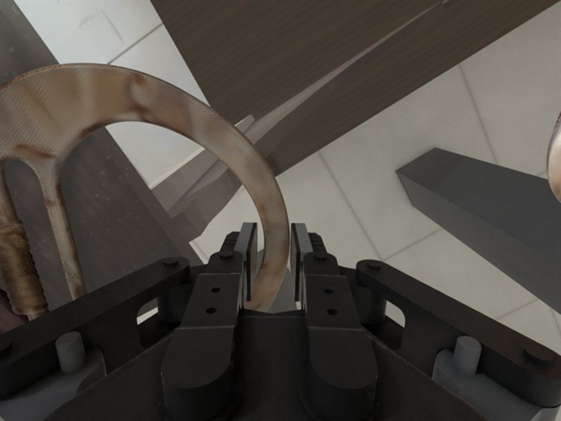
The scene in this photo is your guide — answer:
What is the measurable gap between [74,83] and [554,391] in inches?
6.96

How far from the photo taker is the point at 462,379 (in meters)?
0.071

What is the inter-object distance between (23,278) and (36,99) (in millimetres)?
88

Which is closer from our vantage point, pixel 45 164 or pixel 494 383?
pixel 494 383

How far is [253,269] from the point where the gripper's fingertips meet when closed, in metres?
0.018

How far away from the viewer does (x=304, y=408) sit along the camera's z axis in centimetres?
5.5

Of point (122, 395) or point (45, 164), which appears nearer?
point (122, 395)

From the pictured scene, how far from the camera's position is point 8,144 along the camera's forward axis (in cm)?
13.3

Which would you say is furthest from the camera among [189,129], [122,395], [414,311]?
[189,129]

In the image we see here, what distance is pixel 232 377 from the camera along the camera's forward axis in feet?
0.200

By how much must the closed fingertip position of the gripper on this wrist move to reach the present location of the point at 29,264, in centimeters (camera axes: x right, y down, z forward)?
(-12.0, 0.9, 0.2)

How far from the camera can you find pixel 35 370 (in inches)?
2.68

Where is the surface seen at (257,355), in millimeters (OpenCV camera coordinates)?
(-5, 32, 68)

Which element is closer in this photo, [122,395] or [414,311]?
[122,395]

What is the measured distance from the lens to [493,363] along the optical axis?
0.071 meters

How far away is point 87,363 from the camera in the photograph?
2.90 inches

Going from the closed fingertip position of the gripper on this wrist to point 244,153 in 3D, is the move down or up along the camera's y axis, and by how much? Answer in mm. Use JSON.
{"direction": "up", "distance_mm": 43}

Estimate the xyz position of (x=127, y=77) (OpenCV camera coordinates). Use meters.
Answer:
(-0.062, -0.054, 0.127)

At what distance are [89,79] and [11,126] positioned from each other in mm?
40

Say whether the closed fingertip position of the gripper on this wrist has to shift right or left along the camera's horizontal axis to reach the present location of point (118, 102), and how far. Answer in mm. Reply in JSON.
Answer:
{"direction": "left", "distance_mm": 64}

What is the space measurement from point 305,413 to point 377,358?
2.2 centimetres

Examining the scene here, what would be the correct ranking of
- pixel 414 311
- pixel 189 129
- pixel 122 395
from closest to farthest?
pixel 122 395
pixel 414 311
pixel 189 129

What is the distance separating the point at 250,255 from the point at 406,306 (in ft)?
0.190

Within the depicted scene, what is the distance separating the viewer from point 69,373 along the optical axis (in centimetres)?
7.1

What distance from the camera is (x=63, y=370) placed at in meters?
0.071

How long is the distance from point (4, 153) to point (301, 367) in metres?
0.152

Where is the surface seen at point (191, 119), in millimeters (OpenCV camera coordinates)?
(-38, -39, 133)
